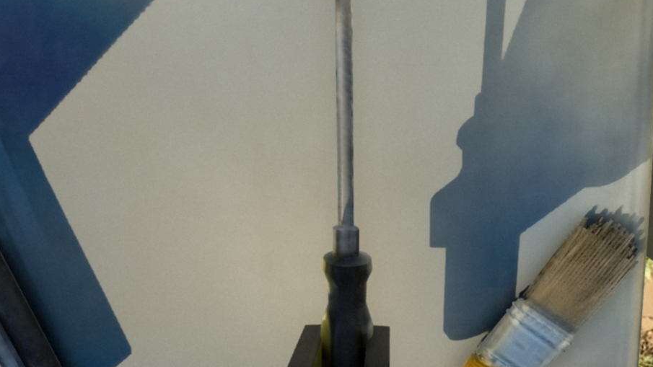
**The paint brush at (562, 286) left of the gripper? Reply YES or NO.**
NO

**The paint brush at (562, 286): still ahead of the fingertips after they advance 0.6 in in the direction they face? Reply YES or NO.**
YES

